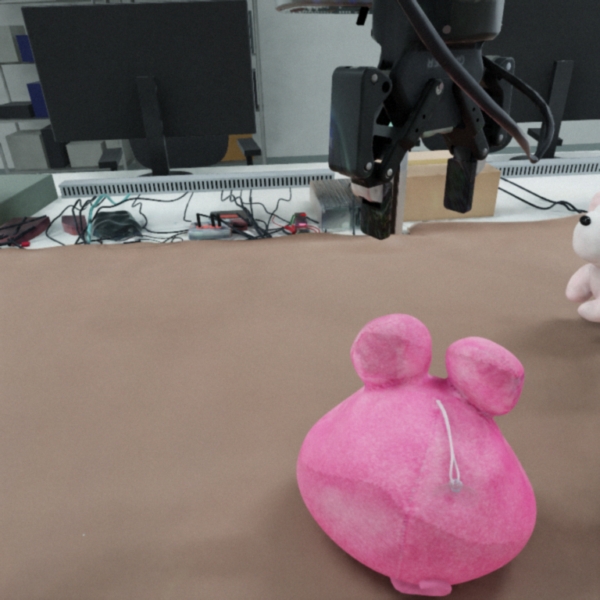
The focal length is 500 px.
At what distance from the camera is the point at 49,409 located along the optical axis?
24.18 inches

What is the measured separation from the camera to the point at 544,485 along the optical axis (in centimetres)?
49.3

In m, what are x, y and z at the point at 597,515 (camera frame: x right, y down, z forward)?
(0.275, 0.199, 0.462)

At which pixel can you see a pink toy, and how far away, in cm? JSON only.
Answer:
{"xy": [409, 464], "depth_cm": 35.8}

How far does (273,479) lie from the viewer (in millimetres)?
510

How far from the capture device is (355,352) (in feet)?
1.296

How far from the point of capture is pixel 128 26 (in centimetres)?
135.2

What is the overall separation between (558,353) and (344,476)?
1.461 feet

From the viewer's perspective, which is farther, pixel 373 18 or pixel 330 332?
pixel 330 332

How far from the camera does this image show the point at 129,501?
491 mm

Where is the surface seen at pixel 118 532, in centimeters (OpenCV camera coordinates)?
(-16.8, 21.5, 46.2)

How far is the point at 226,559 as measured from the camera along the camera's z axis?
43.5 centimetres

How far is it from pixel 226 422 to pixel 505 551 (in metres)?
0.323

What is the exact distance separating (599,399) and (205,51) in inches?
50.93

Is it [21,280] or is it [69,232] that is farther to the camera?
[69,232]

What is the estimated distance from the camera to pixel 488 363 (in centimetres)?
35.7

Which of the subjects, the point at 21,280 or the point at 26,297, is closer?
the point at 26,297

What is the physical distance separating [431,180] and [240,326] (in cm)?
61.9
